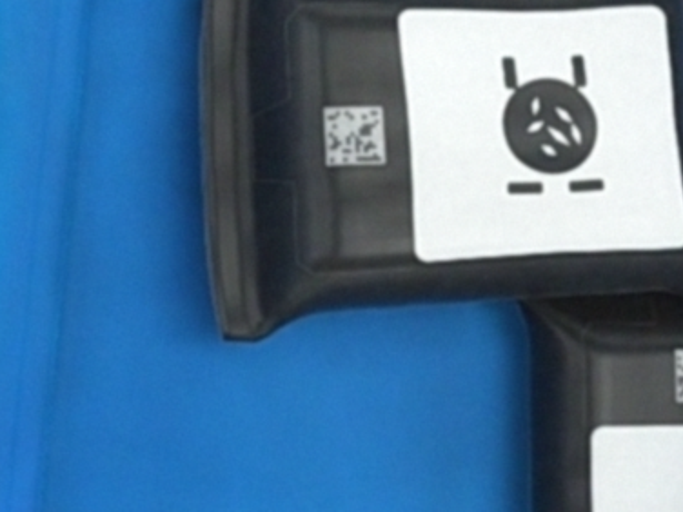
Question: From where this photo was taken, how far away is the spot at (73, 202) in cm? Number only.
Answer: 27.0

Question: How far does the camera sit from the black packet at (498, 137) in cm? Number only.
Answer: 25.3

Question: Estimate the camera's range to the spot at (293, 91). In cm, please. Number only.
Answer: 24.7

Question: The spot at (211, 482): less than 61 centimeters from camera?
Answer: Yes.

